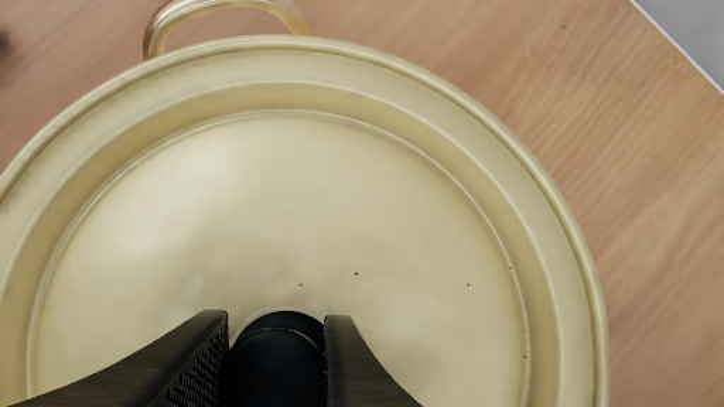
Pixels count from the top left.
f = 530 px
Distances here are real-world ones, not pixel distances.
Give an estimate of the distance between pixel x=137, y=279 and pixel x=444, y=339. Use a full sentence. A string stretched from pixel x=137, y=279 to pixel x=444, y=339 would measure 0.079 m.
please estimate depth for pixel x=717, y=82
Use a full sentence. The camera depth at pixel x=717, y=82 is 0.254 m.
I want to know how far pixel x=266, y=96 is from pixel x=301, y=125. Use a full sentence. Measured point to point, pixel x=266, y=96 and pixel x=301, y=125 are 0.012 m apart.
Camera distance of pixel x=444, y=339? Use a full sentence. The photo places pixel x=444, y=339 at a depth of 0.136 m.
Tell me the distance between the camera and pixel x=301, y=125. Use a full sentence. The camera is separated from pixel x=301, y=125 by 0.144 m.
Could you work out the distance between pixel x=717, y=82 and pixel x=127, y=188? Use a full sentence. A straight line from pixel x=717, y=82 to pixel x=127, y=188 would be 0.265 m long.
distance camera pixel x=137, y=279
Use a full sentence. Seen from the camera, pixel x=137, y=279 lies at a depth of 0.132 m.
